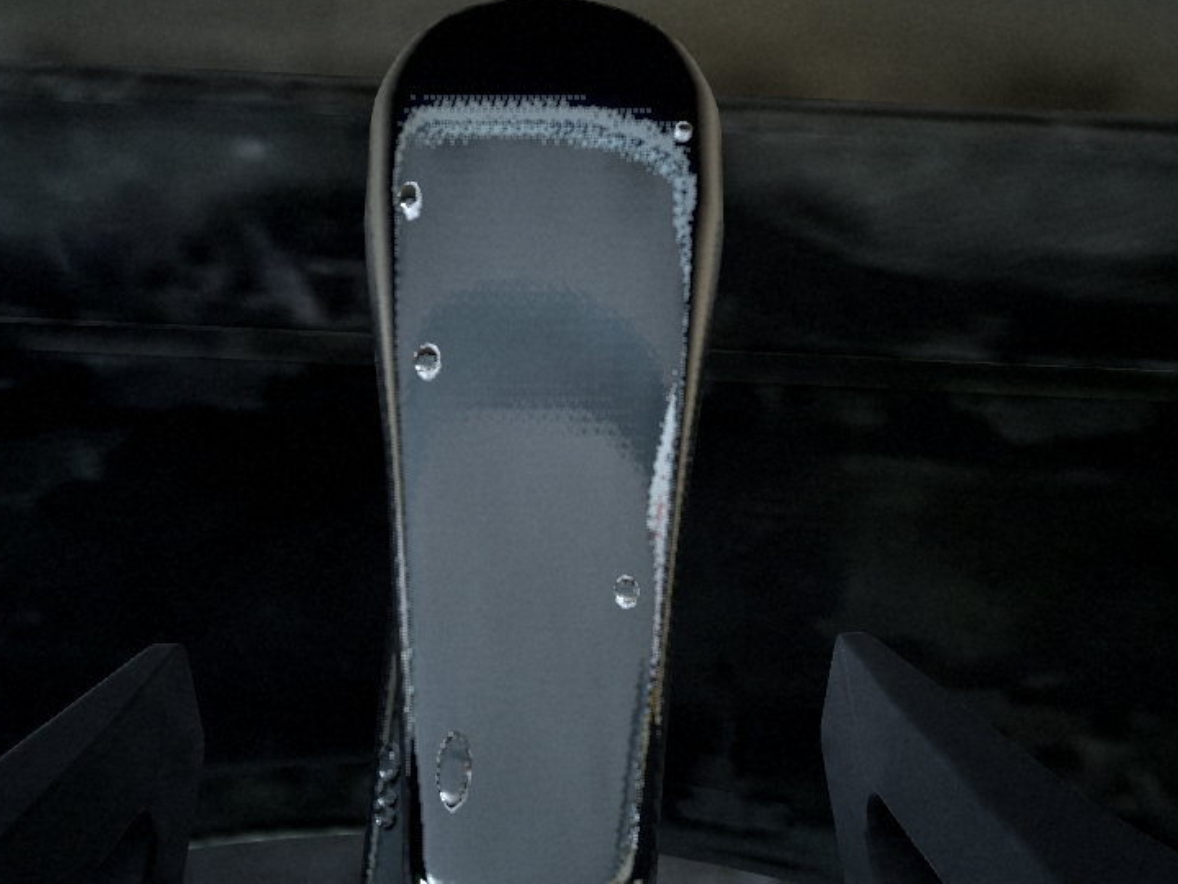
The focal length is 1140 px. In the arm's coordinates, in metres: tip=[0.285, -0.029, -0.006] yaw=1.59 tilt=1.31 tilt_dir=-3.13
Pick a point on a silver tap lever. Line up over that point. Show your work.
Silver tap lever: pixel (575, 220)
Going straight down, the gripper lands at: (516, 715)
Offset right in the image ≈ 0.007 m
Offset up in the image ≈ 0.056 m
Image right, in the arm's axes = (cos(yaw), sin(yaw)) = (cos(1.59), sin(1.59)) = (-0.019, 1.000)
Image up, in the arm's axes = (-sin(yaw), cos(yaw)) = (-1.000, -0.019)
Move = offset right × image right + offset up × image up = 0.007 × (-0.019, 1.000) + 0.056 × (-1.000, -0.019) = (-0.056, 0.006) m
New position = tip + move = (0.285, -0.029) + (-0.056, 0.006) = (0.229, -0.023) m
Distance to move = √((-0.056)² + 0.006²) = 0.056 m
Lined up already (within 0.02 m)? 0.056 ≥ 0.02, so no
